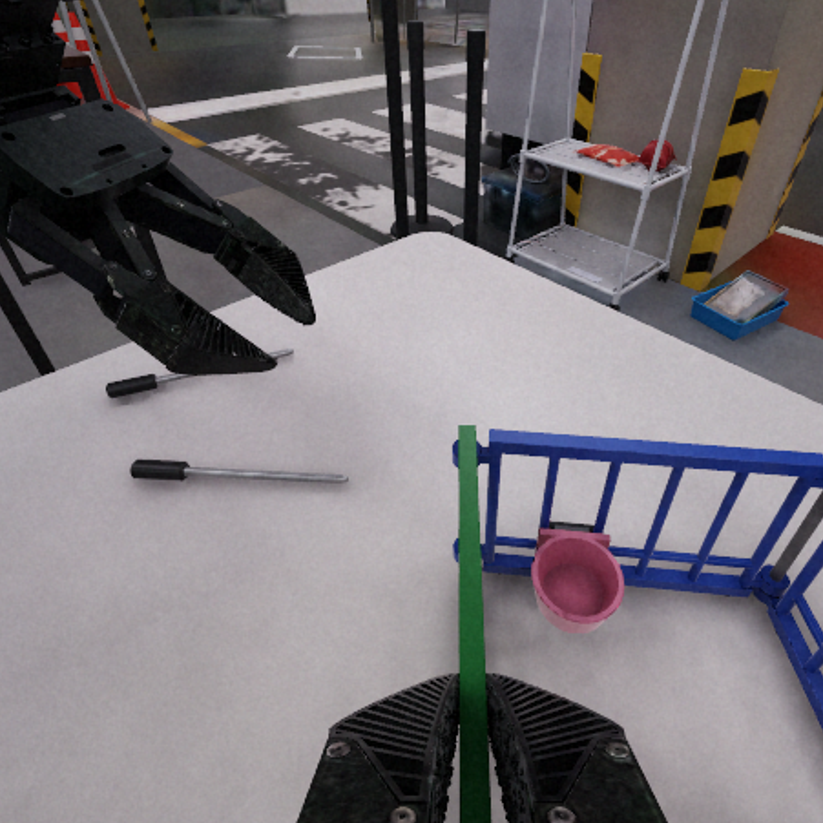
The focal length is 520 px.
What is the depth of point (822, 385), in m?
1.653
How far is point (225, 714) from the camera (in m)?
0.247
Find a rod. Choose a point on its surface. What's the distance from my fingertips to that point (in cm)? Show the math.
Where the fingertips would meet: pixel (472, 697), depth ≈ 16.3 cm
Rod: pixel (157, 468), depth ≈ 35.0 cm
Forward = object depth - fingertip depth = 35.0 - 16.3 = 18.7 cm
Right of the fingertips ≈ -20.4 cm
Down from the fingertips ≈ -2.6 cm
Distance = √(forward² + right² + down²) = √(18.7² + (-20.4)² + (-2.6)²) = 27.8 cm
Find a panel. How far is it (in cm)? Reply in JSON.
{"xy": [469, 530], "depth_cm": 19.8}
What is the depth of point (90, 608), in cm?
28.8
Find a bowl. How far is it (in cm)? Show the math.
Pixel: (579, 590)
Edges: (577, 524), (577, 633)
Size in the image = 633 - 524 = 109 px
True size ≈ 5.2 cm
Distance from the camera = focal length × true size / size in the image = 520 × 5.2 / 109 = 24.8 cm
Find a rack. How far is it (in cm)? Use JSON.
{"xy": [586, 274], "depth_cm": 205.1}
